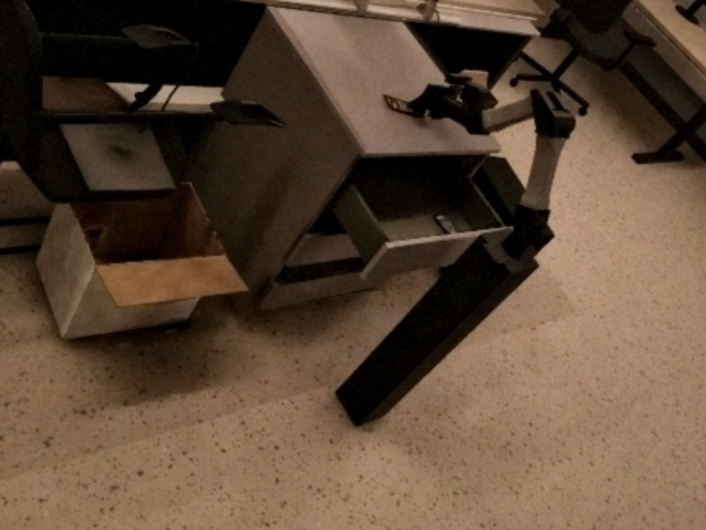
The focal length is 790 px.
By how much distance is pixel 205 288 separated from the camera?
86.29 inches

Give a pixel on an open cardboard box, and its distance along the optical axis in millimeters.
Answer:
(152, 281), 2123 millimeters

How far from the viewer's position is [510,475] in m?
2.894

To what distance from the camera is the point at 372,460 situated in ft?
8.598

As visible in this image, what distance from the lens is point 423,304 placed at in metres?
2.368

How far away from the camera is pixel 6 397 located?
6.961ft

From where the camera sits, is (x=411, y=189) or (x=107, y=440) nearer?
(x=107, y=440)

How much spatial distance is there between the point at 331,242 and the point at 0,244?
1.032 m

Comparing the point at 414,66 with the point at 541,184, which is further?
the point at 414,66

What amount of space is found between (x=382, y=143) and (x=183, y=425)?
1017 mm

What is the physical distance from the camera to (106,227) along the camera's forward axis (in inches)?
95.84

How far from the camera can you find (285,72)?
2.357 meters

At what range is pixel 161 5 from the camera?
2221 millimetres

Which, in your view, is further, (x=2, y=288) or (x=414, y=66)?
(x=414, y=66)

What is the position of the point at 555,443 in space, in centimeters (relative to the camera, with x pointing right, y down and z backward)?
(78.7, 69.5, -312.5)

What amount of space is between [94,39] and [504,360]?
2072mm

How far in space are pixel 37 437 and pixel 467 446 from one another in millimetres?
1495

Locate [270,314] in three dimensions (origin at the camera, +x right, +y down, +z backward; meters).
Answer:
(-0.294, 0.177, -2.798)
